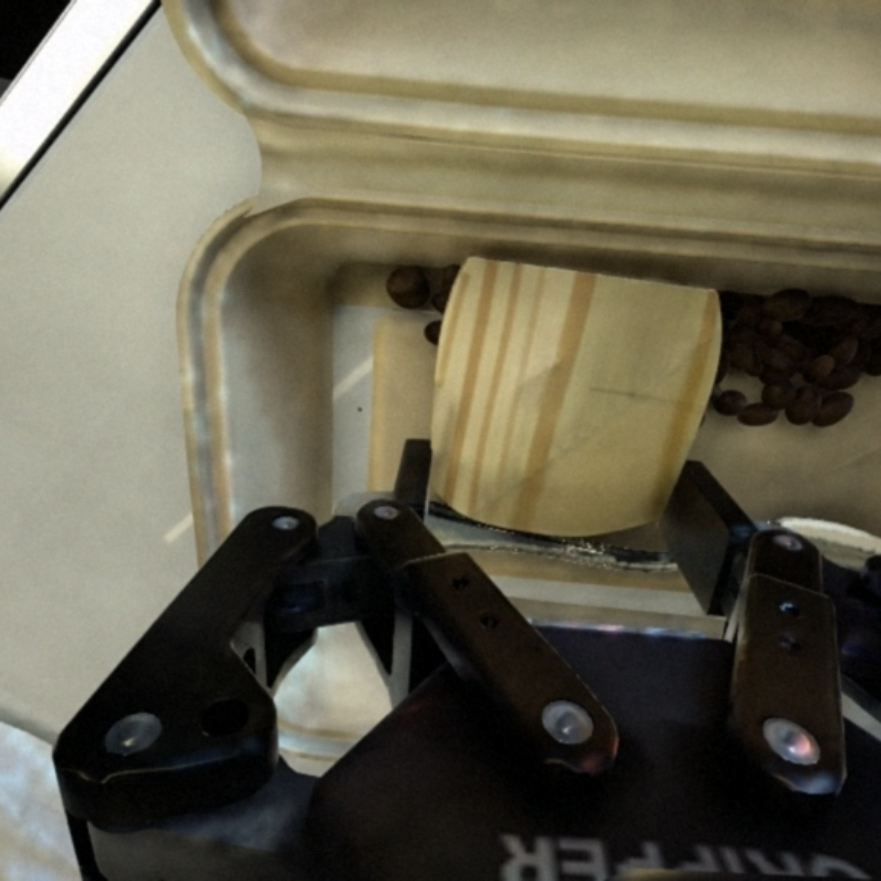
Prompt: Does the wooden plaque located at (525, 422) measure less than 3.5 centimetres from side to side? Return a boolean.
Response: false

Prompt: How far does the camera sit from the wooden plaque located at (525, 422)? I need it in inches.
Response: 5.9

